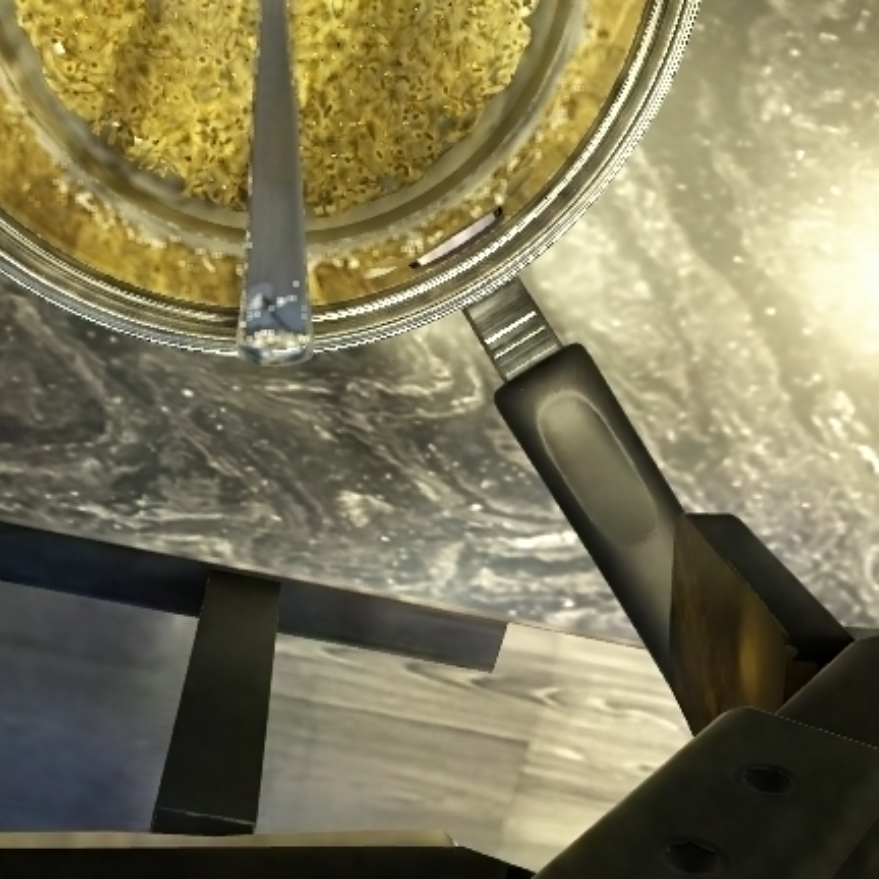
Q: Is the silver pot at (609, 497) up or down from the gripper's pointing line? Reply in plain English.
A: The gripper should go down.
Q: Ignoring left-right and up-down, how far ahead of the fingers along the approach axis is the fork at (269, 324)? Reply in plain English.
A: 9.8 cm ahead.
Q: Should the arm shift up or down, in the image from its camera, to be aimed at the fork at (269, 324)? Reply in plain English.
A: Head up to aim at the fork at (269, 324).
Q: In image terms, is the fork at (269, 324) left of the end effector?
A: Yes.
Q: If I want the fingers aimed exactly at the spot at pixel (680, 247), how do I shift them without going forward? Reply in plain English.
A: Correction is 9.6 cm right and 2.4 cm up.
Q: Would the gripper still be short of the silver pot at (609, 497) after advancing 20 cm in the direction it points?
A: No.
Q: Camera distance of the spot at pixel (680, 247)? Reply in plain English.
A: That's 33.0 cm.
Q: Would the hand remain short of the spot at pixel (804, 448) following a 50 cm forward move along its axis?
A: No.
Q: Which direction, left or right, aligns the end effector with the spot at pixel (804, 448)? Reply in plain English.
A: It's right for the spot at pixel (804, 448).
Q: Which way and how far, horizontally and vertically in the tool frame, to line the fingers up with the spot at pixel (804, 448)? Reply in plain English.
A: You'd move 14.2 cm right and 4.0 cm down.
